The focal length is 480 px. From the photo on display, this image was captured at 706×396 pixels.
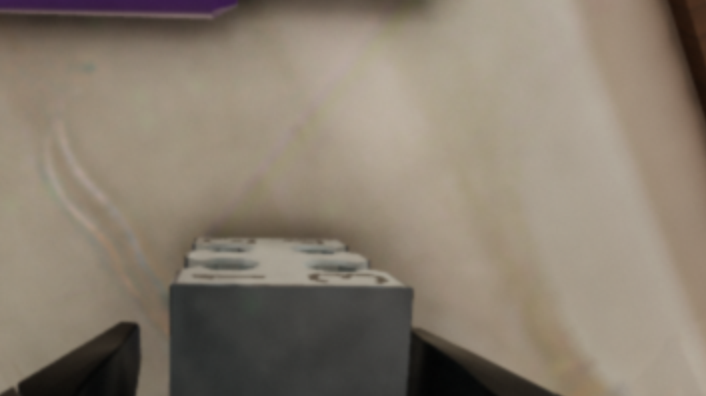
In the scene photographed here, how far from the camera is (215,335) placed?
0.246 ft

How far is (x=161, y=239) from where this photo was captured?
0.409 feet

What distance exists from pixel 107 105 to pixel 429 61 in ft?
0.28

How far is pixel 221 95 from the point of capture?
0.12m

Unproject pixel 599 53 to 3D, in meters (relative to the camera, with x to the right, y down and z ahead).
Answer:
(0.061, -0.037, 0.149)

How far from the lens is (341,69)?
0.13 metres

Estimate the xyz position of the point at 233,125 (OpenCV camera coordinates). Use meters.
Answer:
(-0.033, -0.019, 0.126)

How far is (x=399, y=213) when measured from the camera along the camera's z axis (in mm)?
141

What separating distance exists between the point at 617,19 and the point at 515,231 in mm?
60

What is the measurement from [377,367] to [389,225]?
0.06m

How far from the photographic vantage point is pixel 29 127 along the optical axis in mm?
113

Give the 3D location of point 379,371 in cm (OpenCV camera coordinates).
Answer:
(0.3, 2.9, 8.2)

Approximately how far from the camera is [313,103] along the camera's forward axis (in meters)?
0.13

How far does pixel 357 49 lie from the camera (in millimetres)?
132

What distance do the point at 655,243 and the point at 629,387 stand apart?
44 mm

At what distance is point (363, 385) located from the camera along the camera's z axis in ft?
0.27
